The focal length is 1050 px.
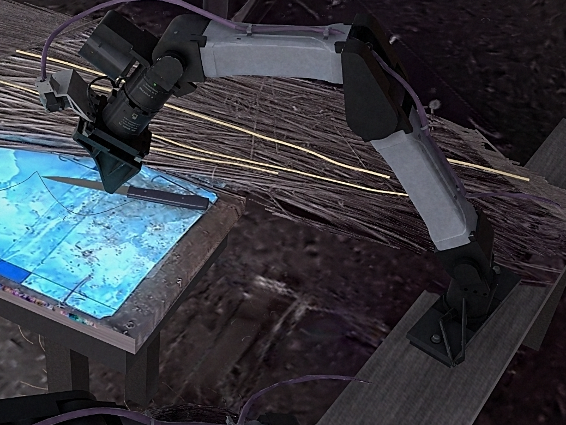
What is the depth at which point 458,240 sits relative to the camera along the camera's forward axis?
4.473 feet

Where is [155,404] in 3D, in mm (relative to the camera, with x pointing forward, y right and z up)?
(1887, -230, -347)

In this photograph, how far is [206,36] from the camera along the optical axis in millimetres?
1273

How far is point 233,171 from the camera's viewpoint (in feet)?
5.187

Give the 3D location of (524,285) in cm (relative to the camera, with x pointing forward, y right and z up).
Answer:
(156.2, 36.2, -11.0)

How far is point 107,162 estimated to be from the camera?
1.419 meters

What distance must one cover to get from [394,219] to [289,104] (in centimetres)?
26.4

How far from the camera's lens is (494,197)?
1.631m

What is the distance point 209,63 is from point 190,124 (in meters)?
0.348

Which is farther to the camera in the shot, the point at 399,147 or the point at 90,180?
the point at 90,180

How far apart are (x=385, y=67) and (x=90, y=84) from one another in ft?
1.265

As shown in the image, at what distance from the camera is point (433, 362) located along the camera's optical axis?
143.2cm

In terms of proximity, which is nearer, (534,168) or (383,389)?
(383,389)

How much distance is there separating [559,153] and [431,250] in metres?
0.395

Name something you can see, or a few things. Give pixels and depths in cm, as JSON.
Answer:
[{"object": "knife", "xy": [157, 198], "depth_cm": 151.5}, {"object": "pale yellow strand", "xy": [196, 114], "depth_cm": 162.8}]

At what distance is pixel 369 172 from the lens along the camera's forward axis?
1.602 metres

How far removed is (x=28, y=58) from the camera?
168.3cm
